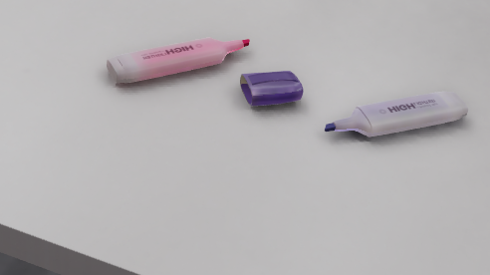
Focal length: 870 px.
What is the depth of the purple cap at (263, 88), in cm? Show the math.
Physical span ≈ 4.2 cm
Opposite edges: (242, 90), (302, 86)
Span in pixels = √((302 - 242)² + (90 - 86)²) = 60 px
Depth = focal length × physical span / span in pixels = 870 × 4.2 / 60 = 60.9 cm
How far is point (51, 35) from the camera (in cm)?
62.9
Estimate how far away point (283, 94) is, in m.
0.59
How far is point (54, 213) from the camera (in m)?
0.50
